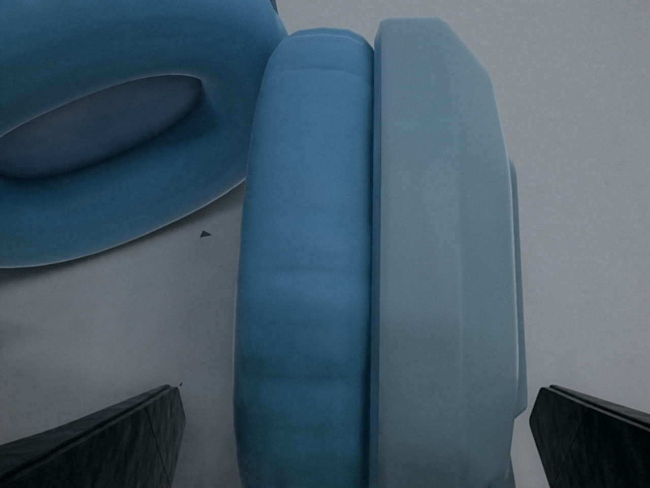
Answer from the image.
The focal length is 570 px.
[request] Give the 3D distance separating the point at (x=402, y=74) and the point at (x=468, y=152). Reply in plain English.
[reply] ~1.8 cm
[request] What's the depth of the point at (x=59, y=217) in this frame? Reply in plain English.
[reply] Somewhere near 15.2 cm.
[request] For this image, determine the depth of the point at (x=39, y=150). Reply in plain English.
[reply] Approximately 14.6 cm.
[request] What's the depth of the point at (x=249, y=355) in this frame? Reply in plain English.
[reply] 8.0 cm from the camera.
